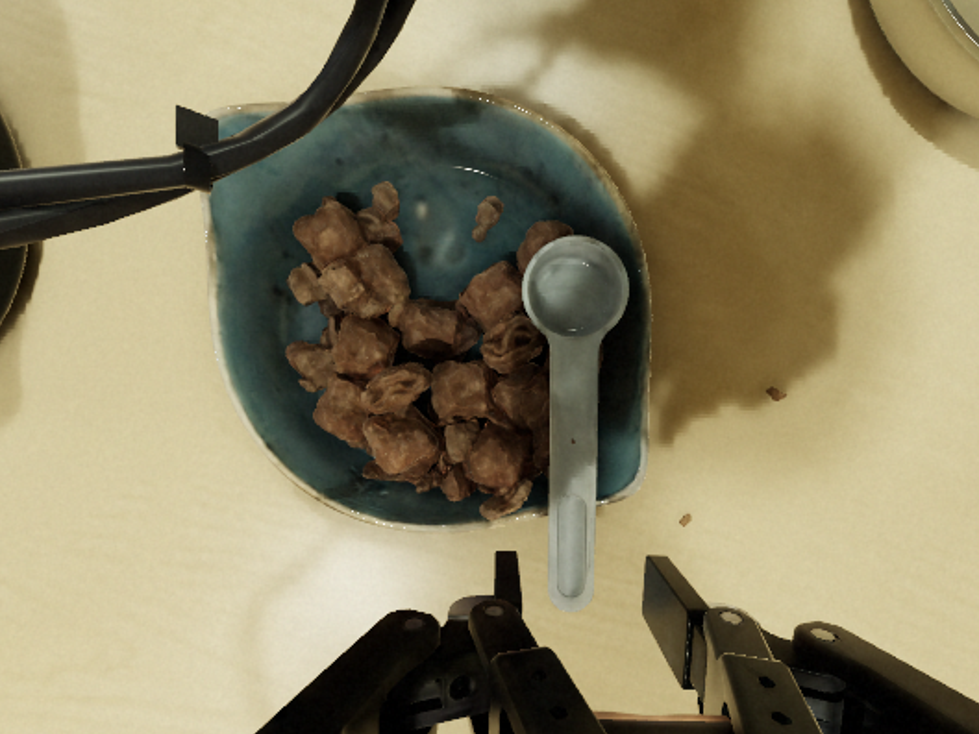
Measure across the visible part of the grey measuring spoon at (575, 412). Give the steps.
Real span ≈ 15.3 cm
Endpoints: (575, 235), (575, 611)
Apparent span = 611 − 235 = 376 px
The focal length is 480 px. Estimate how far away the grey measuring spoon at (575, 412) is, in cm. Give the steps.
Depth = focal length × real span ÷ apparent span = 480 × 15.3 ÷ 376 = 19.5 cm
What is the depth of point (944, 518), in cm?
24.6
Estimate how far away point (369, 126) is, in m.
0.198
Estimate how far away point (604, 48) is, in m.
0.225
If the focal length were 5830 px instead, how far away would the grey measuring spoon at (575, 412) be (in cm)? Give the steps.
Depth = focal length × real span ÷ apparent span = 5830 × 15.3 ÷ 376 = 237.2 cm
